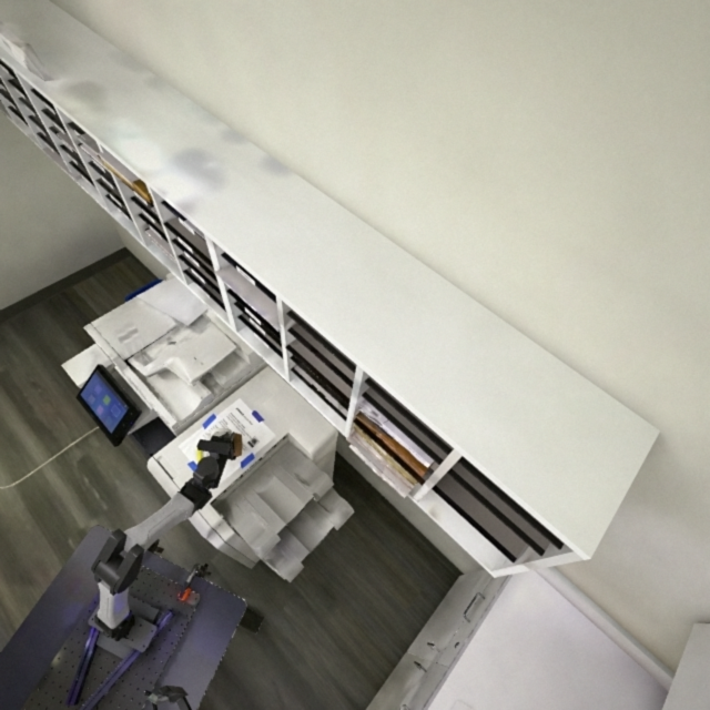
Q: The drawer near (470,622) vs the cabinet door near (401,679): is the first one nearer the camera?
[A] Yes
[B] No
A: A
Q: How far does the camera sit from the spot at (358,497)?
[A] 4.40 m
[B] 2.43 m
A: B
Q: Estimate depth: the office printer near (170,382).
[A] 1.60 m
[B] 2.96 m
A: A
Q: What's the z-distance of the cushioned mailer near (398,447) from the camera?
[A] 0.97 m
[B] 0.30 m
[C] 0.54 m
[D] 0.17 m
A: A
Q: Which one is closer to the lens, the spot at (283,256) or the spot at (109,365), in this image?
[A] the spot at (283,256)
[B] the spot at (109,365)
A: A
